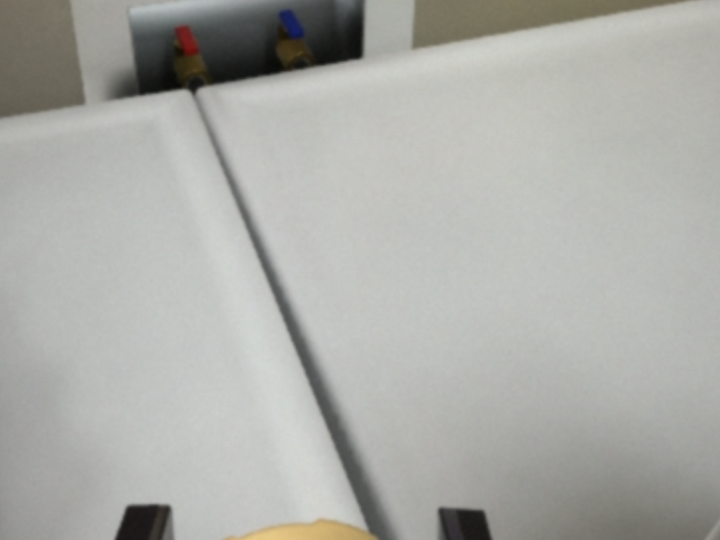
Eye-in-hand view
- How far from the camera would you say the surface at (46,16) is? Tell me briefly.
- It's roughly 0.872 meters from the lens.
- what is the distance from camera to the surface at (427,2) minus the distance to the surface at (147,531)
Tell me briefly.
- The surface at (427,2) is 0.803 meters farther back.
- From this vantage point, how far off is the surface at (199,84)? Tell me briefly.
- It's 0.952 meters away.
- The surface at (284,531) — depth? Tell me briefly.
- Somewhere near 0.182 meters.
